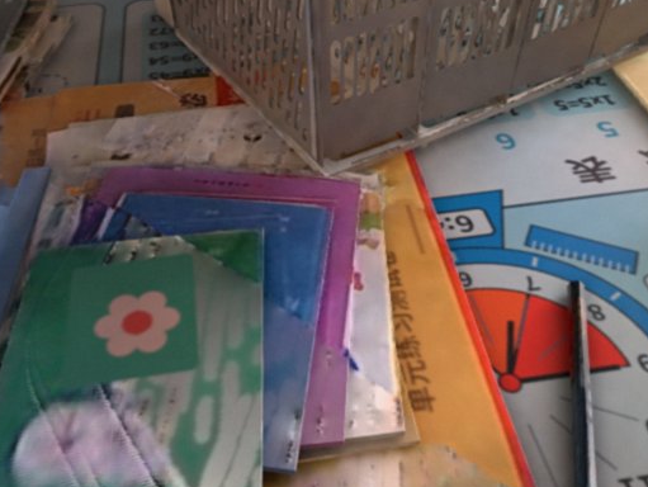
Operator: quick check: point (485, 102) or the purple notebook at (337, 318) closer to cam?
Options: point (485, 102) | the purple notebook at (337, 318)
Robot: the purple notebook at (337, 318)
Operator: For this image, determine the depth of the workbook at (370, 307).
Options: 36 cm | 66 cm | 11 cm | 20 cm
Robot: 36 cm
Operator: Which lies at the greater depth: the blue notebook at (291, 332) or the green notebook at (75, 450)?
Options: the blue notebook | the green notebook
Robot: the blue notebook
Operator: Which is further into the scene, point (142, 171) or the blue book stand at (0, 275)?
Options: the blue book stand at (0, 275) | point (142, 171)
Robot: point (142, 171)
Operator: How far apart are the workbook at (370, 307) and the blue notebook at (291, 332) in real space, point to point?
Options: 5 cm | 16 cm | 7 cm | 11 cm
Robot: 5 cm
Operator: In terms of depth, which comes first from the camera: point (109, 91) or point (283, 485)?
Options: point (109, 91) | point (283, 485)
Robot: point (283, 485)
Operator: which one is more distant point (38, 320) or point (145, 165)
Options: point (145, 165) | point (38, 320)
Robot: point (145, 165)
